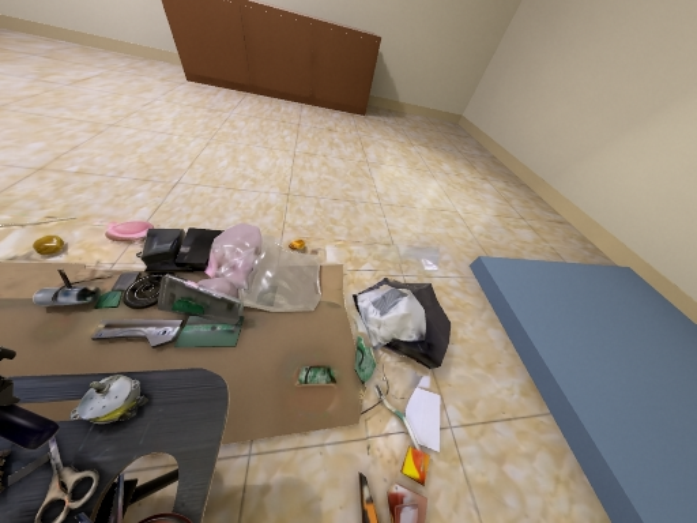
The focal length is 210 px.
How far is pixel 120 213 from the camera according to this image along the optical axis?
0.77 meters

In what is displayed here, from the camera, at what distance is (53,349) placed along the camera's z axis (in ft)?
1.59

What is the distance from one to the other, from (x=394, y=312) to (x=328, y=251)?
0.36 meters

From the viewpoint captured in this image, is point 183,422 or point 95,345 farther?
point 95,345

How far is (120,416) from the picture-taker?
0.26 m

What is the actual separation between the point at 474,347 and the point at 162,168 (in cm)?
153.2

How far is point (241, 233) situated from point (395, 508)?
821mm

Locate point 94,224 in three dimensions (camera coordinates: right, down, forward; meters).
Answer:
(-0.892, -0.132, 0.724)

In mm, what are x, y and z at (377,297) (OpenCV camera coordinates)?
(95, 117, 670)

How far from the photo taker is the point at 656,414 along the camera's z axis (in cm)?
58.9

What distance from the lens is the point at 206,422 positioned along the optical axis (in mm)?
272

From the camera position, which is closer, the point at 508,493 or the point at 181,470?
the point at 181,470

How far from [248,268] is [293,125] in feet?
4.66

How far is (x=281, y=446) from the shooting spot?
0.46 metres

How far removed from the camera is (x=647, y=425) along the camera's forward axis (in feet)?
1.85

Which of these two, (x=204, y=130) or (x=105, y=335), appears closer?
(x=105, y=335)

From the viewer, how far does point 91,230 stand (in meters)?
0.71
